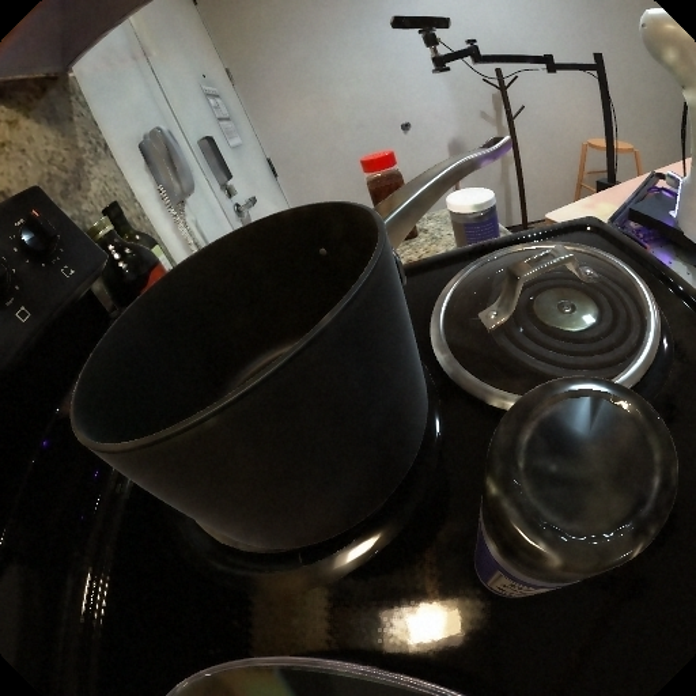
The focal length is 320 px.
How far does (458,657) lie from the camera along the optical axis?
8.8cm

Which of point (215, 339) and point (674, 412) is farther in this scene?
point (215, 339)

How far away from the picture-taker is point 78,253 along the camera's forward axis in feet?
0.794

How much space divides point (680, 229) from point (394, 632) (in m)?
0.677

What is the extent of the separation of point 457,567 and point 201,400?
0.690 ft

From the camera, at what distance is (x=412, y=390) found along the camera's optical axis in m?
0.137

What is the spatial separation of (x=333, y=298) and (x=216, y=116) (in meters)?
1.255

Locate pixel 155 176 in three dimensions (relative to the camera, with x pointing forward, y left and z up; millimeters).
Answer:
(559, 436, 389)

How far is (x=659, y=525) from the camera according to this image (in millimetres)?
31

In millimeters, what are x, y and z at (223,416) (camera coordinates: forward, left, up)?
(74, 31, -17)

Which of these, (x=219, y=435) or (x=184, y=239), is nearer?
(x=219, y=435)

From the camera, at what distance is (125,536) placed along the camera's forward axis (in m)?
0.190

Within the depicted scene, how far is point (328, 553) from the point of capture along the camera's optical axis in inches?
5.99

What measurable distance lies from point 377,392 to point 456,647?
0.416 feet

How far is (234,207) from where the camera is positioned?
3.087 feet

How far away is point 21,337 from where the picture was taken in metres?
0.162

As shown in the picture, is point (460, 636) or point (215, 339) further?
point (215, 339)
